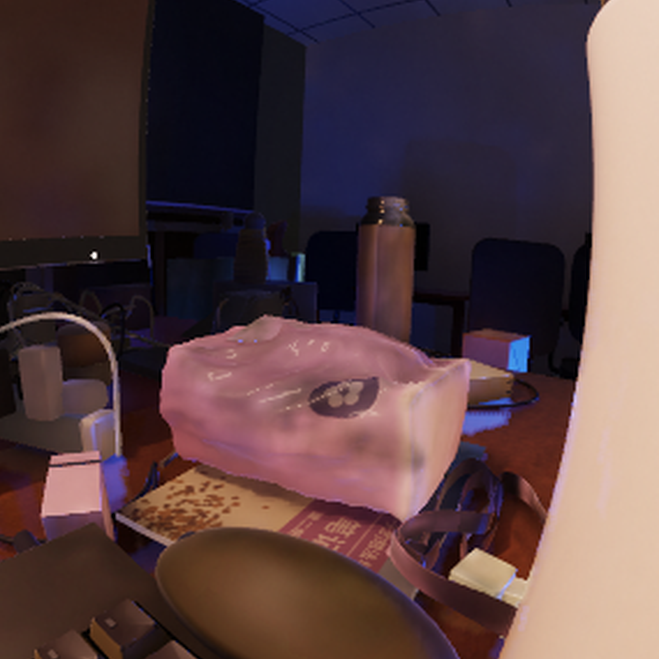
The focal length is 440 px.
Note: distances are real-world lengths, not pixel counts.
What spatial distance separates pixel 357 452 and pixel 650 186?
0.15 metres

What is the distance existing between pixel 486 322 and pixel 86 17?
6.001 feet

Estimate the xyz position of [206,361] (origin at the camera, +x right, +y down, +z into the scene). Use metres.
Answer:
(-0.060, 0.015, 0.211)

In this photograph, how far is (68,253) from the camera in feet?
0.78

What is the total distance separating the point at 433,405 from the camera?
0.575 feet

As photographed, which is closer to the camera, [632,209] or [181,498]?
[632,209]

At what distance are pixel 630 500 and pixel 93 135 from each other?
31.5 centimetres

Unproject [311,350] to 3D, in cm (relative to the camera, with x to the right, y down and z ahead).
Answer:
(-0.9, 1.0, 20.8)

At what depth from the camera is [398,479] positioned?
0.17m

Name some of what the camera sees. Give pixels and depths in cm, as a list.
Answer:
- lanyard (452,521): 17.1 cm
- dark oval mouse (311,627): 8.4 cm
- chair (505,285): 179.5 cm
- pink tissue pack (267,421): 18.2 cm

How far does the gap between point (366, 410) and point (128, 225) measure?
8.14 inches

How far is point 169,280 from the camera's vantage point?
1136 millimetres

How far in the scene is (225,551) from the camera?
106mm

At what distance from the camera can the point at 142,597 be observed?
4.17 inches

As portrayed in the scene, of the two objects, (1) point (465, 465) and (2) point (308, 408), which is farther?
(1) point (465, 465)

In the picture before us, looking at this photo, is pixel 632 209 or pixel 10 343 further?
pixel 10 343

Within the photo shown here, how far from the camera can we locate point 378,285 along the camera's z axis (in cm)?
52.5

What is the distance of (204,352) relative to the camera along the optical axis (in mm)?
218
